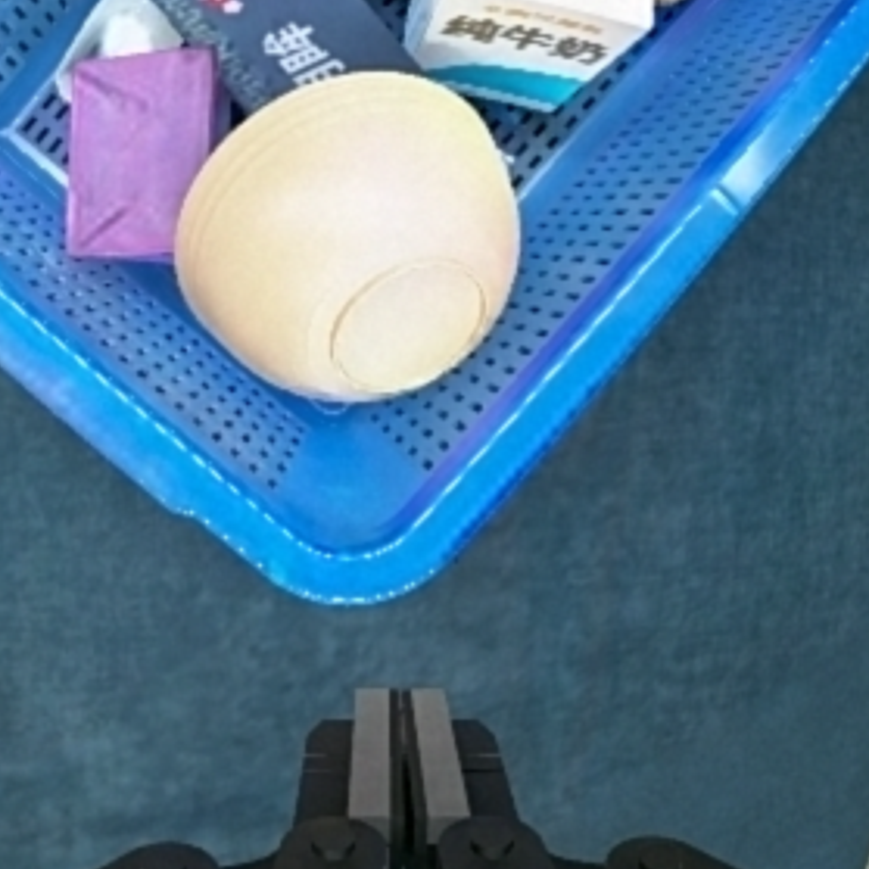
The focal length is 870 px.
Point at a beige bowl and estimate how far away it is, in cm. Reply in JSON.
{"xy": [303, 222], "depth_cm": 22.9}
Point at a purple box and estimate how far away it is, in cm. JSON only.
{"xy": [113, 163], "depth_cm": 25.6}
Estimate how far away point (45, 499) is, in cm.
34.2
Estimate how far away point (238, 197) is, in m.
0.236
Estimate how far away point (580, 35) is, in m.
0.239
